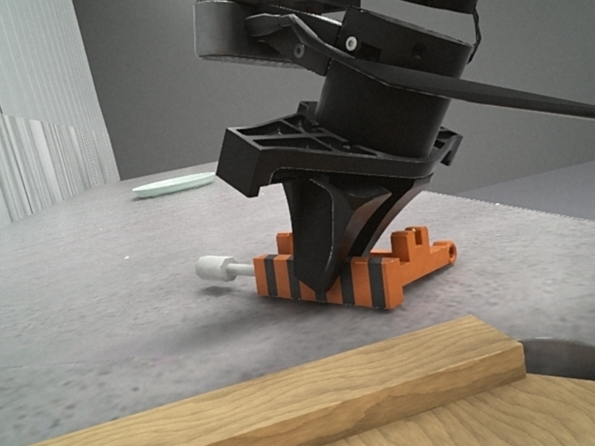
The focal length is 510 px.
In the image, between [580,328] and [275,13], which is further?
[275,13]

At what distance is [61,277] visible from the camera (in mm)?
474

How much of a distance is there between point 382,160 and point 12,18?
1.84 m

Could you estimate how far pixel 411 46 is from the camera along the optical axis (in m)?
0.20

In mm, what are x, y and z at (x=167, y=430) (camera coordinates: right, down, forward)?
(-42, 68, 169)

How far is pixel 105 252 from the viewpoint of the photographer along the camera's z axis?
0.56 m

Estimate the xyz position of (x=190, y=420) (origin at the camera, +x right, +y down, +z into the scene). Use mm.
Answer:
(-36, 66, 172)

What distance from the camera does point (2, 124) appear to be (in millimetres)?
1304

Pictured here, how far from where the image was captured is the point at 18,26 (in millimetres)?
1684

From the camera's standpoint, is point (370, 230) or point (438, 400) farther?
point (370, 230)

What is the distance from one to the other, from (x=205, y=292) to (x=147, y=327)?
5.3 cm

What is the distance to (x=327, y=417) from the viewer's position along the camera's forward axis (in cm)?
16.4

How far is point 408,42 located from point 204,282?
0.741 ft

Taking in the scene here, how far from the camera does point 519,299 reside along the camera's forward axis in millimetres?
226

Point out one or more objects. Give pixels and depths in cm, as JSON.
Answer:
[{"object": "light green plate", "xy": [151, 188], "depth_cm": 111.0}]

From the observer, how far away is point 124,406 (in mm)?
203

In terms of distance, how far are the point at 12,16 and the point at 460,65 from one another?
185.2cm

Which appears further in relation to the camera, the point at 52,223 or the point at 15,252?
the point at 52,223
